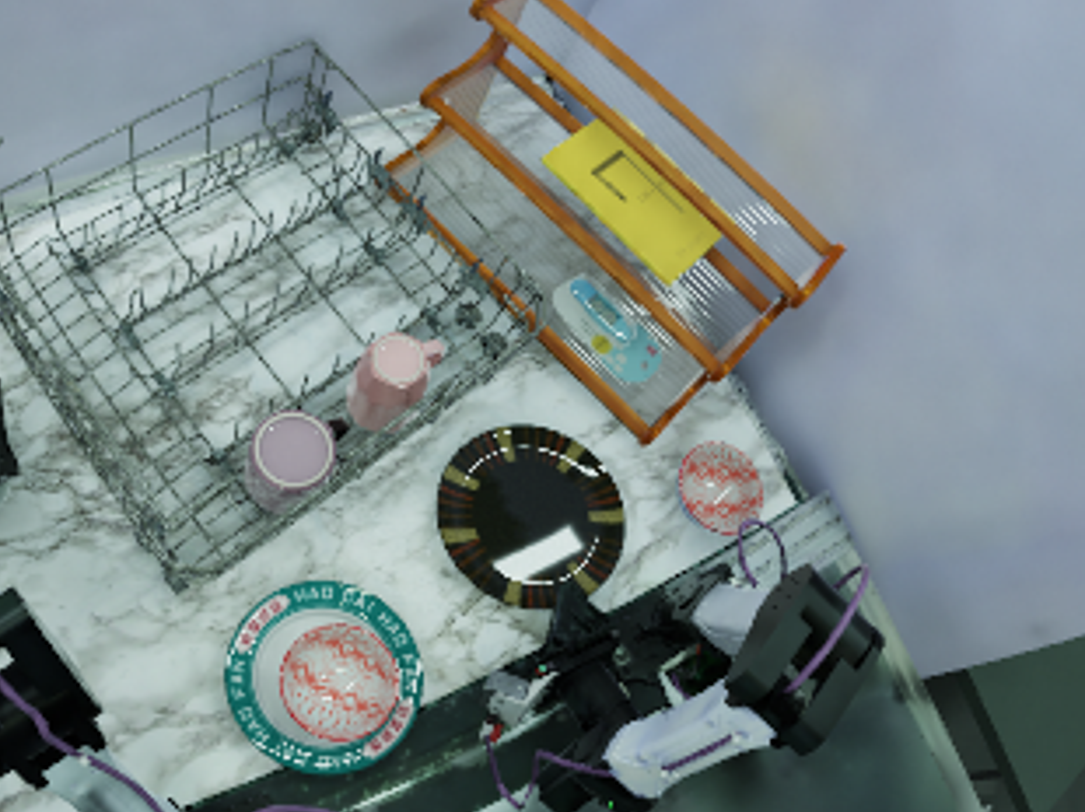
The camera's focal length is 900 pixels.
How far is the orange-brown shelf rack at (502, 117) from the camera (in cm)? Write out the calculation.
Real size ≈ 49.5 cm
Edges: (458, 66), (745, 349)
Size in the image = sqrt((745 - 458)^2 + (349 - 66)^2) = 403 px
Depth = focal length * real size / size in the image = 900 * 49.5 / 403 = 110.5 cm
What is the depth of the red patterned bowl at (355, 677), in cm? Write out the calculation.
Real size ≈ 11.8 cm
Edges: (280, 682), (399, 682)
Size in the image = 399 - 280 = 119 px
Depth = focal length * real size / size in the image = 900 * 11.8 / 119 = 89.2 cm
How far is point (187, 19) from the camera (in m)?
0.95
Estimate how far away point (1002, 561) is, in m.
0.89
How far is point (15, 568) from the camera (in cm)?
86.1
